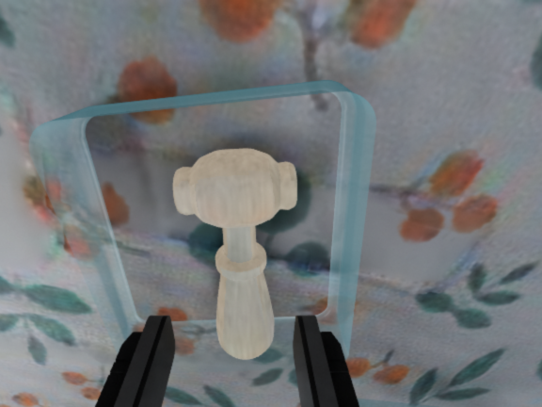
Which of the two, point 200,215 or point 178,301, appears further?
point 178,301

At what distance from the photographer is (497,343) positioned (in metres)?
0.207

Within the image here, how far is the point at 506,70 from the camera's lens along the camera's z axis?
12.1 centimetres

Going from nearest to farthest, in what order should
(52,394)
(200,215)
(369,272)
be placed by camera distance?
(200,215) < (369,272) < (52,394)

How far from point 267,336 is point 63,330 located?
0.137 metres

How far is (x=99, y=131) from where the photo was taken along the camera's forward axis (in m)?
0.123

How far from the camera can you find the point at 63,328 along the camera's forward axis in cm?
18.5

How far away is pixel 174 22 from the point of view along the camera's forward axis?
105 mm

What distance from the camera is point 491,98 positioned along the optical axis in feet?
0.413

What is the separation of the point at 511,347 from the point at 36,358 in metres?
0.322

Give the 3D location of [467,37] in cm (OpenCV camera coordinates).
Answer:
(7.0, -6.0, 11.4)

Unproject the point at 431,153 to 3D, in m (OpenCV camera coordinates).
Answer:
(0.069, -0.022, 0.136)

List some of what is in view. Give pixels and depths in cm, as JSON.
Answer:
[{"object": "light blue plastic box", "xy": [64, 140], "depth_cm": 11.4}, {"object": "beige wooden toy", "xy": [241, 191], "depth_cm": 10.5}]

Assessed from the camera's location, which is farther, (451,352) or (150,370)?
(451,352)

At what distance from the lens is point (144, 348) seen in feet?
0.307

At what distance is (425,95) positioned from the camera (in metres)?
0.124

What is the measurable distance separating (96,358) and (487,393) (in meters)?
0.288

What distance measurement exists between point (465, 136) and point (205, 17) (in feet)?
0.376
